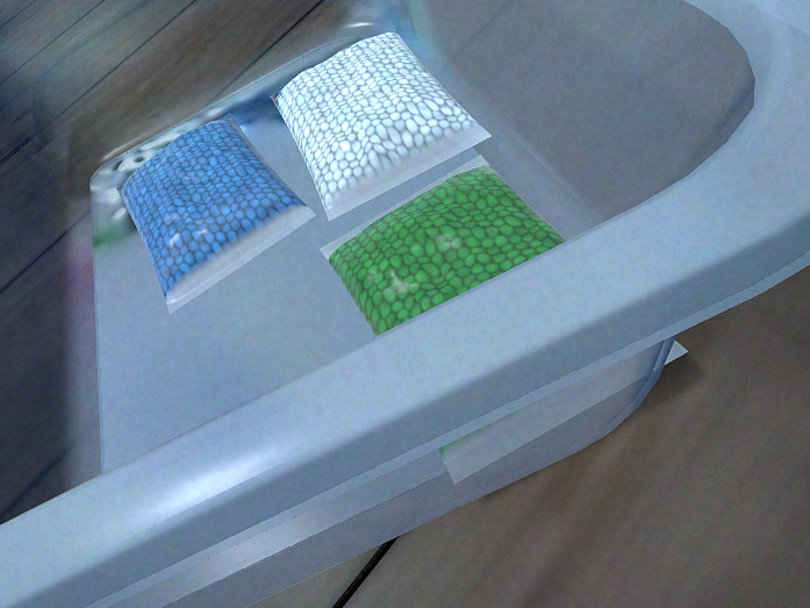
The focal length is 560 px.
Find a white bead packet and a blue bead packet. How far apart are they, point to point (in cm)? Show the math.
White bead packet: pixel (386, 91), depth ≈ 15.0 cm
Blue bead packet: pixel (183, 217), depth ≈ 15.0 cm
Gap in the image plane ≈ 6.4 cm
Depth gap = 15.0 − 15.0 = 0.0 cm
Total distance = √(gap in the image plane² + depth gap²) = √(6.4² + 0.0²) = 6.4 cm
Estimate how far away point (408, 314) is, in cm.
10.9
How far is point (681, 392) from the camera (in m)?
0.099
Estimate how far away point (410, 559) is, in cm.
10.0
